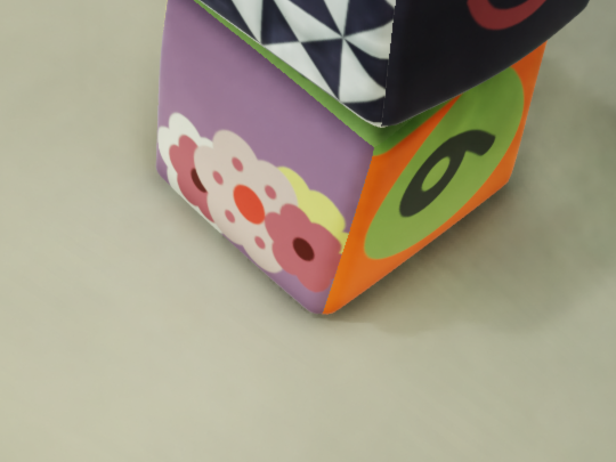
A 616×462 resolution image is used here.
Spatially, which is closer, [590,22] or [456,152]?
[456,152]

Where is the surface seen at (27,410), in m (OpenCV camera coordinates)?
(-0.074, 0.047, 0.518)

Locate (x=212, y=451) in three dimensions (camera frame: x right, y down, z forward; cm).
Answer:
(-2.5, 5.8, 51.7)

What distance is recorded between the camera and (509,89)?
534 mm

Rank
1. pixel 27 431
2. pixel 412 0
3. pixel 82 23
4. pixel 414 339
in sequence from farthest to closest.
pixel 82 23, pixel 414 339, pixel 27 431, pixel 412 0

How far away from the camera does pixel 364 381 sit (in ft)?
1.76

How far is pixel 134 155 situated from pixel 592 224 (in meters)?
0.14

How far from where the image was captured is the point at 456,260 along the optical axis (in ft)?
1.86

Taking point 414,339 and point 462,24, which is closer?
point 462,24

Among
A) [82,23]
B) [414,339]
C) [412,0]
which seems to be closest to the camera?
[412,0]

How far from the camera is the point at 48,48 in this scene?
1.966ft

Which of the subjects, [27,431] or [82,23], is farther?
[82,23]

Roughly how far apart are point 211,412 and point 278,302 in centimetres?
4.2

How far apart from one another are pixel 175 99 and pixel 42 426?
9.7cm

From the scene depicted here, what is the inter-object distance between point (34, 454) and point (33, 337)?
3.7cm

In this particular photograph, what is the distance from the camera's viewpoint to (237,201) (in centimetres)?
54.4

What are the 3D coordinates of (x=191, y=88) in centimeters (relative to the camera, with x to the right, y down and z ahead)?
(-3.2, -3.9, 53.2)

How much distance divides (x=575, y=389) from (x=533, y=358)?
0.048ft

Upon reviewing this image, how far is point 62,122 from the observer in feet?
1.91

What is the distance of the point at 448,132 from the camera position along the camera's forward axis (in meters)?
0.52

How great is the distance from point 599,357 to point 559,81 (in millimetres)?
105

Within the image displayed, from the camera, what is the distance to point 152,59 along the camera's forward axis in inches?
23.70

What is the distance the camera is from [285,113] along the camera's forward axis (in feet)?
1.66
